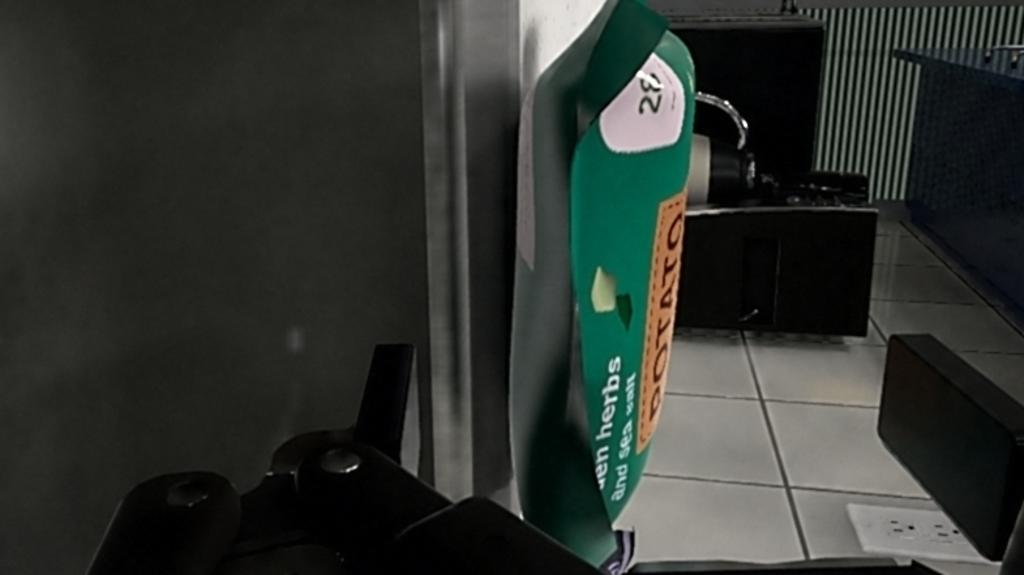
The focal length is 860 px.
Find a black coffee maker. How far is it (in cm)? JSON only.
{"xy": [804, 245], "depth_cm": 119.1}
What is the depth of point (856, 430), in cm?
100.8
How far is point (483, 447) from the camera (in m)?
0.24
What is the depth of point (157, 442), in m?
0.23
